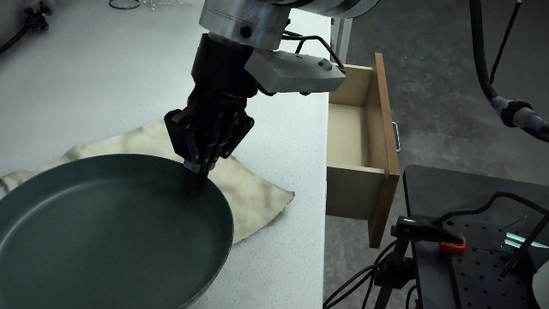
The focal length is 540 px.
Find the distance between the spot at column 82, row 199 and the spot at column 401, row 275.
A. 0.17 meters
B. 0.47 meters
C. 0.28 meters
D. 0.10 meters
B
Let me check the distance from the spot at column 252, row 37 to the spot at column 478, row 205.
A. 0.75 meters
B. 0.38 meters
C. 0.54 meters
C
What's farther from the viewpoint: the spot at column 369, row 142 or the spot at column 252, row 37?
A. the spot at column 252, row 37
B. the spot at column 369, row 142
B
